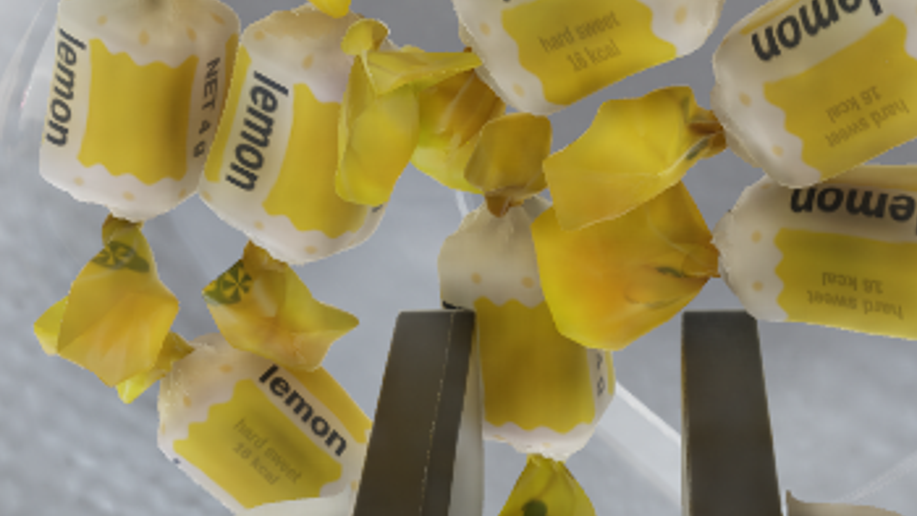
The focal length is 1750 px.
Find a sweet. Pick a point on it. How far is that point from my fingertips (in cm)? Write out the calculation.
Where the fingertips would meet: pixel (579, 397), depth ≈ 16.3 cm
Sweet: pixel (480, 271), depth ≈ 15.6 cm
Ahead = object depth - fingertip depth = 15.6 - 16.3 = -0.7 cm
Right of the fingertips ≈ -0.9 cm
Down from the fingertips ≈ -1.3 cm
Distance = sqrt(ahead^2 + right^2 + down^2) = sqrt((-0.7)^2 + (-0.9)^2 + (-1.3)^2) = 1.7 cm
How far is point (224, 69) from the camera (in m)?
0.167
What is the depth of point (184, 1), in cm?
16.3
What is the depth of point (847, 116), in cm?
13.9
